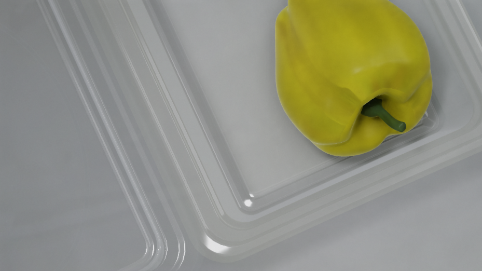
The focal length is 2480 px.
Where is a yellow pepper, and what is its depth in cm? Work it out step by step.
Position in the image: (320, 105)
Edges: (275, 78), (432, 78)
Apparent size = 432 - 275 = 157 px
Actual size ≈ 8.0 cm
Distance from the camera = focal length * actual size / apparent size = 2480 * 8.0 / 157 = 126.4 cm
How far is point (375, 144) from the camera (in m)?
1.269
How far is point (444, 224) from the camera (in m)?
1.296
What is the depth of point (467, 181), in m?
1.301
